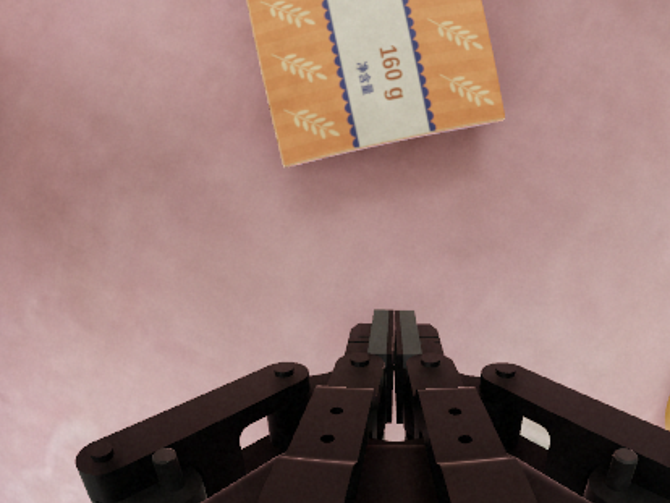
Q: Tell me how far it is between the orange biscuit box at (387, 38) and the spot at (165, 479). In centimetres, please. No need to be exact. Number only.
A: 16
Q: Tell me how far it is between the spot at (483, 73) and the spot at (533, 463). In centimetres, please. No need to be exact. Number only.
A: 14
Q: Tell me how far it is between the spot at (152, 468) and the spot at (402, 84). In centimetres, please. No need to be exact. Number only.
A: 15
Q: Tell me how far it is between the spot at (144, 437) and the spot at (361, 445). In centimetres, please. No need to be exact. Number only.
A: 4
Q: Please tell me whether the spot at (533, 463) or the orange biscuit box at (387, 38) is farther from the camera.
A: orange biscuit box at (387, 38)
